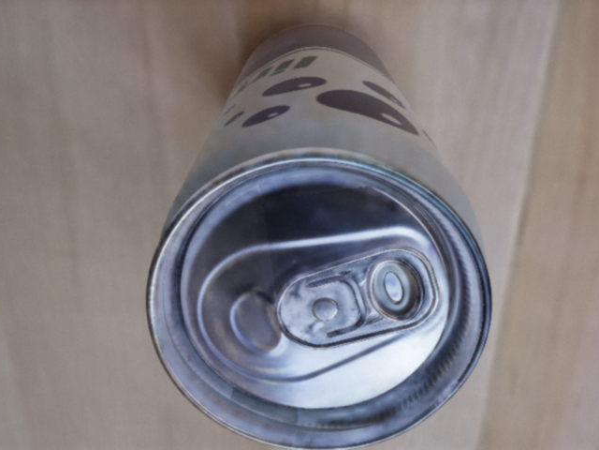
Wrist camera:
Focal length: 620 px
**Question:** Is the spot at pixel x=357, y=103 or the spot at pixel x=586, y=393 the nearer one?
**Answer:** spot at pixel x=357, y=103

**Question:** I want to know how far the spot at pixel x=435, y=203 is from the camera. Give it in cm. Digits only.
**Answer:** 8.1

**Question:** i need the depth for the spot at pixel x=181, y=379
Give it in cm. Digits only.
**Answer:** 9.4

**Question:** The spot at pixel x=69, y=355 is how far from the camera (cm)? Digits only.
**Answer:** 25.8

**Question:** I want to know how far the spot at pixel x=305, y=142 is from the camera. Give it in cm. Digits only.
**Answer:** 8.4

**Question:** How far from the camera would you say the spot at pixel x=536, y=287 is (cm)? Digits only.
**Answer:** 24.0

